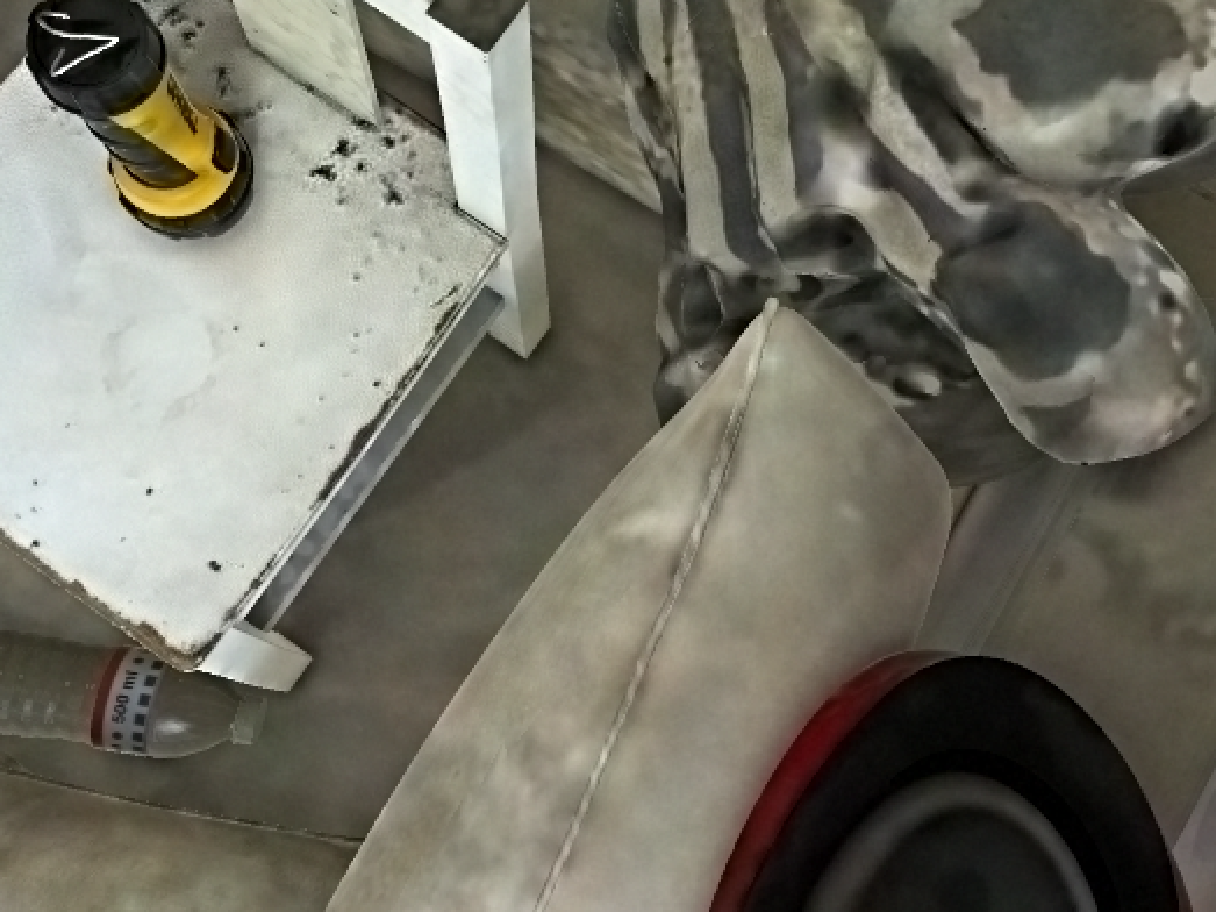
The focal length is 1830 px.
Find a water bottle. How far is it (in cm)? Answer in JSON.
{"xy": [29, 680], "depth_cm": 109.3}
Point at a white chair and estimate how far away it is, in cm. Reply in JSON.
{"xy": [194, 515], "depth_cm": 89.4}
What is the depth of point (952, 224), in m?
0.84
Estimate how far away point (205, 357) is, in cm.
91.4
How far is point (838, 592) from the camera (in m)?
0.80
